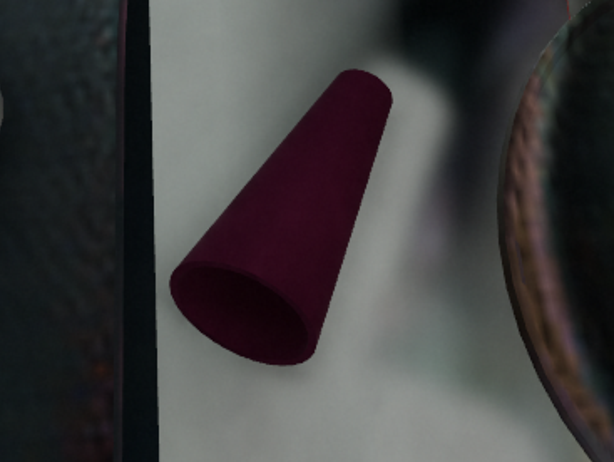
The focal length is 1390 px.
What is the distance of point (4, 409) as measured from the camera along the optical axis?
176 mm

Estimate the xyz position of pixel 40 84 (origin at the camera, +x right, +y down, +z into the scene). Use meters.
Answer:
(-0.037, -0.020, 0.191)

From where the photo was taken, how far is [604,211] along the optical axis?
265 mm

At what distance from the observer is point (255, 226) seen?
1.379 ft

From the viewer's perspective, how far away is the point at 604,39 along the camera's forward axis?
0.278m

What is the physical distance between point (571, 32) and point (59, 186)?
12.5cm

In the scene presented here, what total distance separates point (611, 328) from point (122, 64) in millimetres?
109

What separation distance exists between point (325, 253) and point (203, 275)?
0.142ft

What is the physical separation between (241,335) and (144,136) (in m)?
0.255

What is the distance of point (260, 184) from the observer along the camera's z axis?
0.437m

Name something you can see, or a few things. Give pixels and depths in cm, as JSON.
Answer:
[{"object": "magenta thread cone", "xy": [283, 280], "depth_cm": 41.1}]

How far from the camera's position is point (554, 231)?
26.0 cm

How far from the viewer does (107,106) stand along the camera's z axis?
19.3 centimetres

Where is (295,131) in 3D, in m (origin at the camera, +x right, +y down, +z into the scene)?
(-0.004, -0.033, 0.457)

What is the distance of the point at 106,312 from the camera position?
0.604 ft
